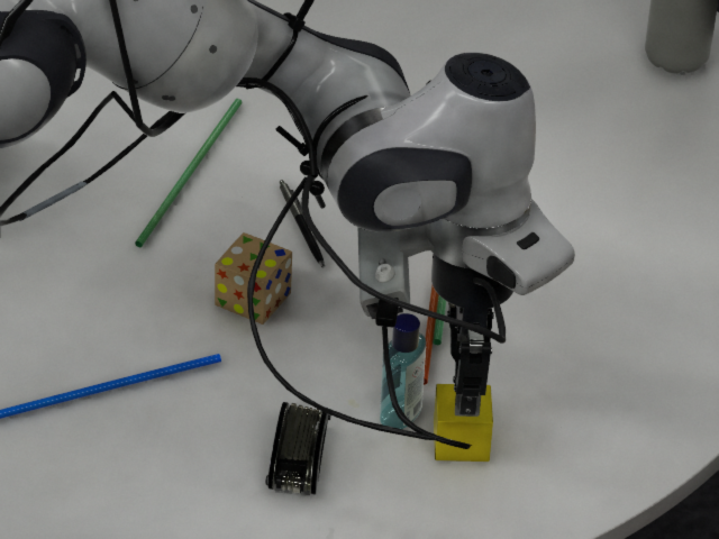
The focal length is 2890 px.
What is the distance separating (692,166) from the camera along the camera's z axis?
9.643ft

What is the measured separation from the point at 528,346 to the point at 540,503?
0.206m

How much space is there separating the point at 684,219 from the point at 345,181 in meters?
0.634

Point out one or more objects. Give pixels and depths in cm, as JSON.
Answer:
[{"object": "green stick", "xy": [185, 177], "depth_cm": 288.5}, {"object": "blue stick", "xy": [173, 370], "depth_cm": 267.5}]

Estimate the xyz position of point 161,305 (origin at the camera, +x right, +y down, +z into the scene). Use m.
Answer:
(-0.189, 0.035, 2.751)

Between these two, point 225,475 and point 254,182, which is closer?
point 225,475

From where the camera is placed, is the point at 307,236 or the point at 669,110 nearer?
the point at 307,236

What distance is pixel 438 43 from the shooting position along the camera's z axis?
3.082m

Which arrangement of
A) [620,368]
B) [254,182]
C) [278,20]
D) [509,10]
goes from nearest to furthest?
1. [278,20]
2. [620,368]
3. [254,182]
4. [509,10]

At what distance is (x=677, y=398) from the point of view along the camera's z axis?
2.681m

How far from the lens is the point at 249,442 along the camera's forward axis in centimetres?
261.6

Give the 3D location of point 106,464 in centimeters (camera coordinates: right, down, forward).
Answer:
(-22.7, 17.5, 258.9)

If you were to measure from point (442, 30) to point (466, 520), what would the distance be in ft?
2.379

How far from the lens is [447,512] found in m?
2.559

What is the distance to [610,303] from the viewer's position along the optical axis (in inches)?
109.32

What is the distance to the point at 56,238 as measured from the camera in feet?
9.250

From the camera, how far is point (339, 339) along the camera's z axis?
272.4cm

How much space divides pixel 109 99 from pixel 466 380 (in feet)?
1.497
